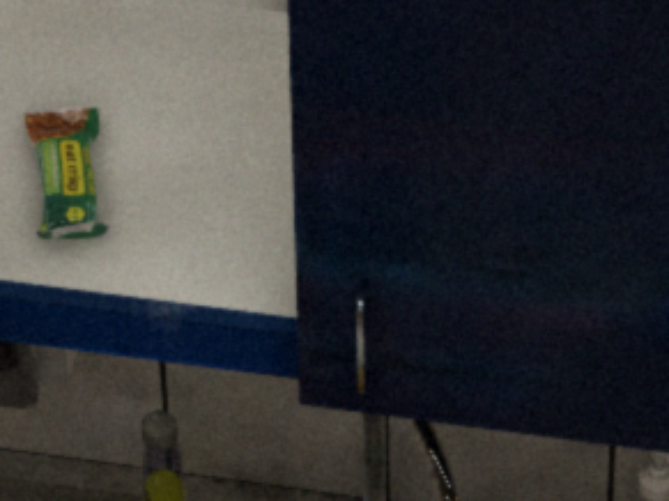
Tell me how far into the scene the green snack bar at <63, 173> sits, measured from the camera.
approximately 3.21 metres

How far is the spot at <49, 433> from where the picture was taken?
approximately 3.85 metres

Which is the far one, the spot at <311, 79> or the spot at <8, 467>?
the spot at <8, 467>

Next, the distance between the spot at <81, 3> and the green snack bar at <63, 173>.
approximately 0.21 metres

Distance from camera: which is greater, the spot at <500, 474> or the spot at <610, 430>?
the spot at <500, 474>

